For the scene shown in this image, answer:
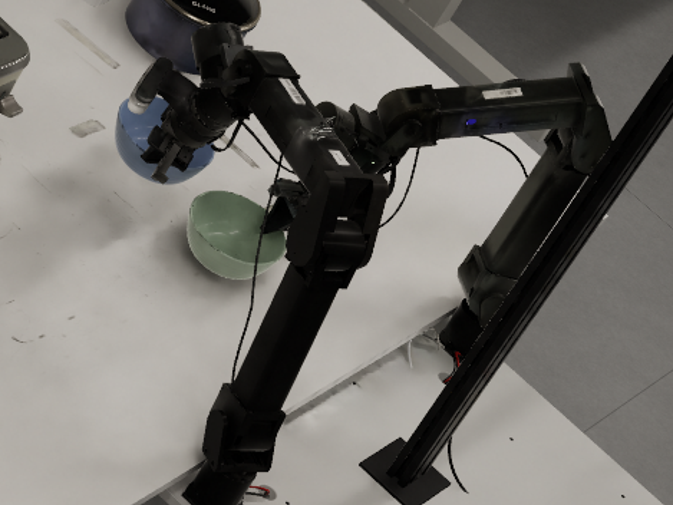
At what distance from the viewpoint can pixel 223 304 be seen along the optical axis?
4.421 metres

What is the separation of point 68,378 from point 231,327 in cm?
29.9

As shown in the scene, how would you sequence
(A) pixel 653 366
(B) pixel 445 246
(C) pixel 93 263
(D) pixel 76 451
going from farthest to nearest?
(A) pixel 653 366 → (B) pixel 445 246 → (C) pixel 93 263 → (D) pixel 76 451

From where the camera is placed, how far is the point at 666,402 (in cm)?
613.4

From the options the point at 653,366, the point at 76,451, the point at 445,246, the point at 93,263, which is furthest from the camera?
the point at 653,366

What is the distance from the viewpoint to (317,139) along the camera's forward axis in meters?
4.041

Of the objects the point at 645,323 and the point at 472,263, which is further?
the point at 645,323

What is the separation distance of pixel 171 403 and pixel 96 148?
1.514 feet

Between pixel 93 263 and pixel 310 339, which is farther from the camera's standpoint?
pixel 93 263

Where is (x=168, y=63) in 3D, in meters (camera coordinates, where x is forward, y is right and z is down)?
(4.251, -0.203, -0.229)

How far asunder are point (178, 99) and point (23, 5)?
557mm

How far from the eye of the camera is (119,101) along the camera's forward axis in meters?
4.646

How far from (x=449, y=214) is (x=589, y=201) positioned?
0.700m

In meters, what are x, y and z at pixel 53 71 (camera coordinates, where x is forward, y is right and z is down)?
(4.625, -0.373, -0.239)

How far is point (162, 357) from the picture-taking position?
4284mm

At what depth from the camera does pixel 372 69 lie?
16.412 feet

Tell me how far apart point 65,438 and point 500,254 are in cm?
73.8

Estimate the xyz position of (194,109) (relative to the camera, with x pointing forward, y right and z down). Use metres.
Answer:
(4.220, -0.171, -0.172)

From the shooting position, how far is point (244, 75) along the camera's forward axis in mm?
4131

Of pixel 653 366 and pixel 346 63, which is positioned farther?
pixel 653 366

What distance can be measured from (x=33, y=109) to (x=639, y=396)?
1867mm

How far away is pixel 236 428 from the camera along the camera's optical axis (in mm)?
4113

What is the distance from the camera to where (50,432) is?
4080 mm
